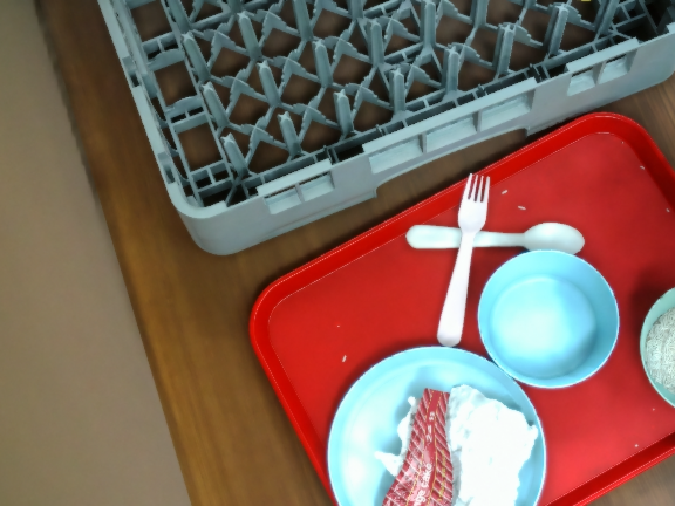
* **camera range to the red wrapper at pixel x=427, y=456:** 856mm
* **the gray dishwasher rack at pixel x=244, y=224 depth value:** 898mm
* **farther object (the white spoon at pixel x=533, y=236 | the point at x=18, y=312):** the white spoon at pixel x=533, y=236
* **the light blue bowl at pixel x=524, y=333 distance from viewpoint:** 907mm
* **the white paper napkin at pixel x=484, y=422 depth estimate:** 865mm
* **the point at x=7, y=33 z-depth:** 867mm
